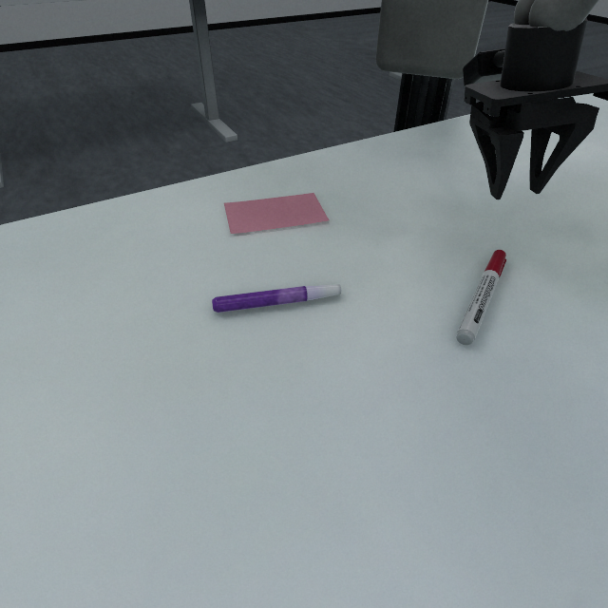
Prompt: Range to the white marker @ (481, 298)? (in centimeters) Number only.
Response: 42

Prompt: The pink paper rectangle @ (289, 214) vs the purple glue pen @ (229, 300): is the first one farther from the camera? (Y/N)
Response: Y.

Prompt: what depth is pixel (568, 105) at
(in centimeters) Number only.
Response: 36

